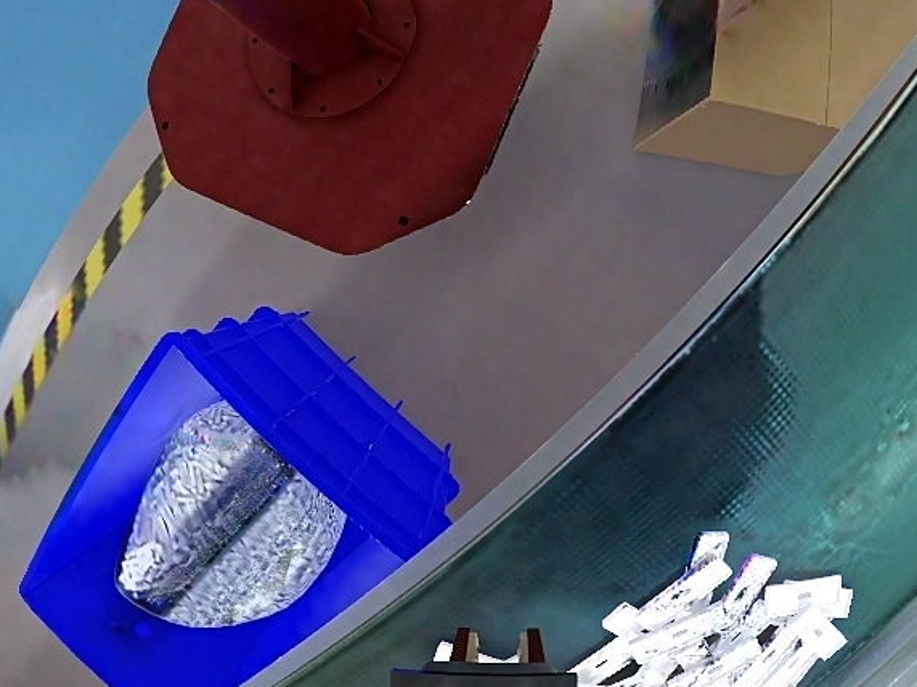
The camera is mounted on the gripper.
how do i move the hand so it points straight at the white cover near (784,634), left/right and up/down Right 108 mm / down 20 mm
How far ahead of the fingertips, along the gripper's axis, is the white cover near (784,634)? 25 mm
